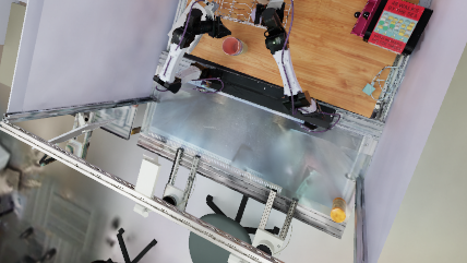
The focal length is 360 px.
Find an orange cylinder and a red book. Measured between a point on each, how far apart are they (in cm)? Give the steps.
Orange cylinder: pixel (338, 210), depth ≈ 162.4 cm
Red book: pixel (387, 31), depth ≈ 147.6 cm
Gap across the image ≈ 79.1 cm
Depth gap = 162.4 - 147.6 = 14.8 cm
Straight-line distance = sqrt(gap across the image^2 + depth gap^2) = sqrt(79.1^2 + 14.8^2) = 80.5 cm
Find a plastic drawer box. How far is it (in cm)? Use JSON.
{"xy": [364, 32], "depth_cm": 157.8}
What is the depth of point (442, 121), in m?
2.225
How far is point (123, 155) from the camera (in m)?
3.236
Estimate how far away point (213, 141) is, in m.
2.040
